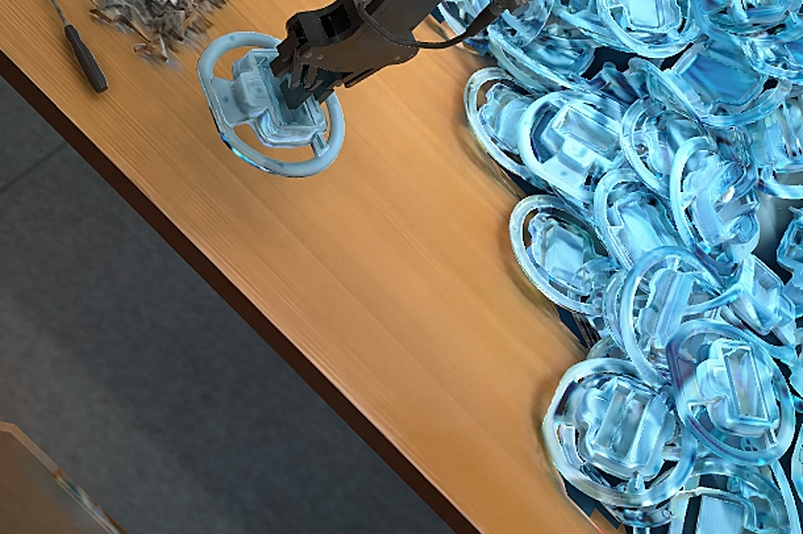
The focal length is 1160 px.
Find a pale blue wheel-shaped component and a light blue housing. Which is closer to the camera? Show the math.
Pale blue wheel-shaped component: pixel (265, 104), depth: about 70.3 cm
Light blue housing: pixel (553, 268), depth: about 85.8 cm
Compare the depths: 70.3 < 85.8
Answer: pale blue wheel-shaped component
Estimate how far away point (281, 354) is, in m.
0.729
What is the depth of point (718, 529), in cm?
77.4
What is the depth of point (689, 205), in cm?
84.3
